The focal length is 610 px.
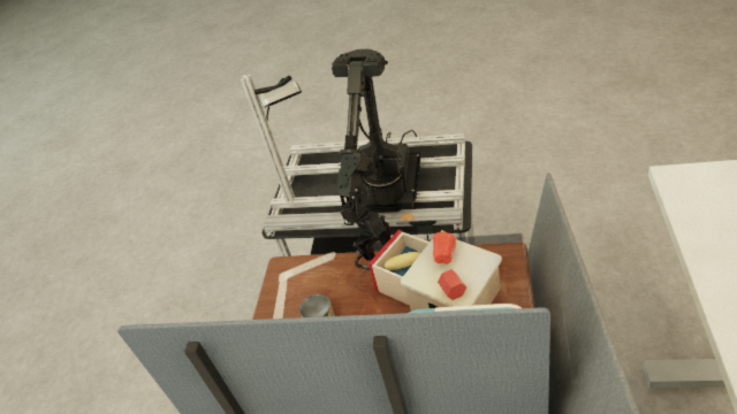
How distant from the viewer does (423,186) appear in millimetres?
1590

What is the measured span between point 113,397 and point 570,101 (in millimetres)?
2246

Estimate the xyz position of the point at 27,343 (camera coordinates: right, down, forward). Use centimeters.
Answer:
(-130.2, 52.0, 233.2)

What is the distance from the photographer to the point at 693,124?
254.0 cm

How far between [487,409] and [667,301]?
3.793 feet

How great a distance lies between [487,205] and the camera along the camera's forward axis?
2417 millimetres

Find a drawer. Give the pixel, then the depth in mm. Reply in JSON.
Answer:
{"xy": [390, 286], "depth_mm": 1275}

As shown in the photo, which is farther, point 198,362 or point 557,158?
point 557,158

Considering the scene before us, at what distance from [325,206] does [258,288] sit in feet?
2.741

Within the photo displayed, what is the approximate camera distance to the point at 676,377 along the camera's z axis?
1.720 m

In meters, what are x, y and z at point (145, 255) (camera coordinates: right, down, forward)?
(-0.938, 0.206, 2.575)

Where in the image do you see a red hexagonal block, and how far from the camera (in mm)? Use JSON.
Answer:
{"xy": [449, 282], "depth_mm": 1124}

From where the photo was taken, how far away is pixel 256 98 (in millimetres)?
1372

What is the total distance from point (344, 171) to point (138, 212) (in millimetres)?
1876

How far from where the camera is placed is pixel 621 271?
206.3cm

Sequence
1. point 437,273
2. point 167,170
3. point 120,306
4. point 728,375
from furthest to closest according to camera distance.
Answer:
point 167,170
point 120,306
point 437,273
point 728,375

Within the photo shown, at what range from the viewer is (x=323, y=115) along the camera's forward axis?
3.116 metres

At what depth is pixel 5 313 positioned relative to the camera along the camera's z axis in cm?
247.6

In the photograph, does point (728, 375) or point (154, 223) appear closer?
point (728, 375)
